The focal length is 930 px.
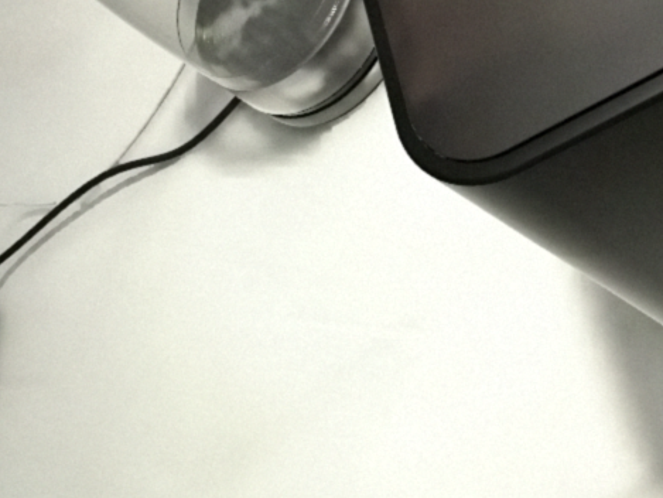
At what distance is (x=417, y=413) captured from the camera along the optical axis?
0.56 metres

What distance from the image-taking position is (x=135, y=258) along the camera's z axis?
777 millimetres

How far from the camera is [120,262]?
786mm

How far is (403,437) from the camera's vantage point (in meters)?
0.57

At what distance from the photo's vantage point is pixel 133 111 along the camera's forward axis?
83.4 cm

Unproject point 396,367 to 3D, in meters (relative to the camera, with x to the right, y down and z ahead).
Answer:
(0.041, 0.074, 0.585)

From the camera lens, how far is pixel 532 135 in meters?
0.27

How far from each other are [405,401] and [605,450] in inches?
5.41

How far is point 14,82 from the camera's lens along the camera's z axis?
3.170 ft

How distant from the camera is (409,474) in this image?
557mm

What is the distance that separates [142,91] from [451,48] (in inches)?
22.98

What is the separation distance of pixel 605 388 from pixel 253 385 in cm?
26.1

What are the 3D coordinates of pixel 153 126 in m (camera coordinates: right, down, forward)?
(-0.145, -0.101, 0.811)

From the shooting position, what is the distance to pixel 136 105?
834 mm

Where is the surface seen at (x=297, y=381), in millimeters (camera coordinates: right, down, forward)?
(-22, 89, 633)

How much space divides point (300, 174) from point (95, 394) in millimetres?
242

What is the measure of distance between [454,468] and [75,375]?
0.37m
